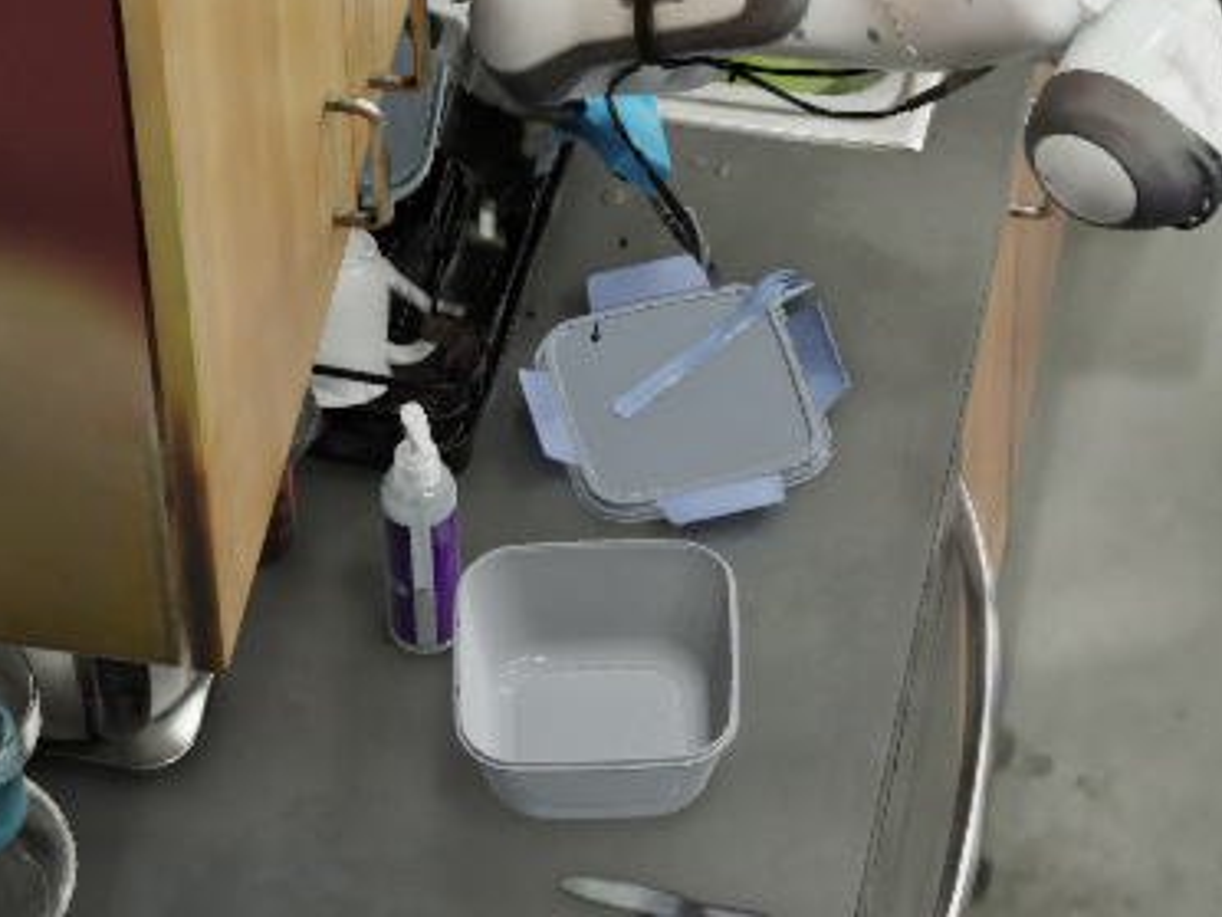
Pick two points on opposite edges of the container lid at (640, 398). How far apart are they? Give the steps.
Physical size ~ 20.6 cm
Edge pixels: (532, 423), (837, 355)
Size in pixels = sqrt((837 - 532)**2 + (423 - 355)**2) = 312 px
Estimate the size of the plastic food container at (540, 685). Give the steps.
Physical size ~ 17.7 cm
Edge pixels: (453, 678), (739, 678)
Size in pixels = 739 - 453 = 286 px
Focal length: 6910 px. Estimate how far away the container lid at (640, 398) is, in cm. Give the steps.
Distance = focal length * physical size / size in pixels = 6910 * 20.6 / 312 = 456.2 cm
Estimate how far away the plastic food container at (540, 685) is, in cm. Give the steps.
Distance = focal length * physical size / size in pixels = 6910 * 17.7 / 286 = 427.6 cm
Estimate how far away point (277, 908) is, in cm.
425.9
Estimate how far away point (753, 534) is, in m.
4.465
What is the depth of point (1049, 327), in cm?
571.9
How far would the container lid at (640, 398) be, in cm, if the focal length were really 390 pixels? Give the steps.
Distance = focal length * physical size / size in pixels = 390 * 20.6 / 312 = 25.8 cm
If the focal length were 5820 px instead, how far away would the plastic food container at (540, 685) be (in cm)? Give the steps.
Distance = focal length * physical size / size in pixels = 5820 * 17.7 / 286 = 360.2 cm
